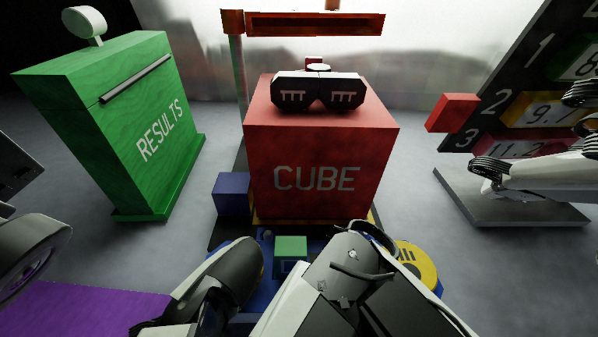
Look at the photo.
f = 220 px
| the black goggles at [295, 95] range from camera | 150 mm |
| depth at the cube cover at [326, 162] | 159 mm |
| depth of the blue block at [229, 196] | 184 mm |
